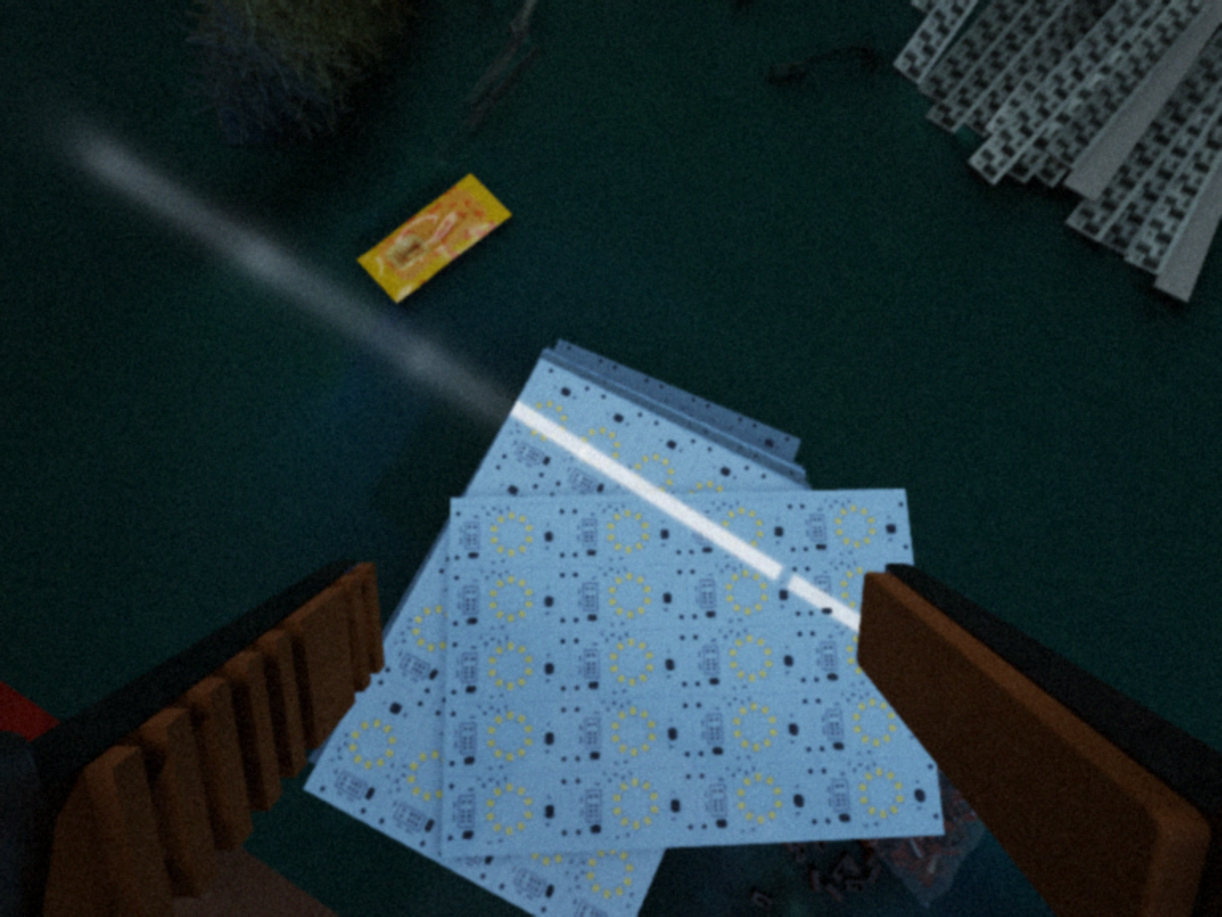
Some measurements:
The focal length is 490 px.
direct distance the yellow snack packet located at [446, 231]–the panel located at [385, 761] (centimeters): 35.1
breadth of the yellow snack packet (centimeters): 4.4
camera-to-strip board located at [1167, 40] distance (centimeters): 42.8
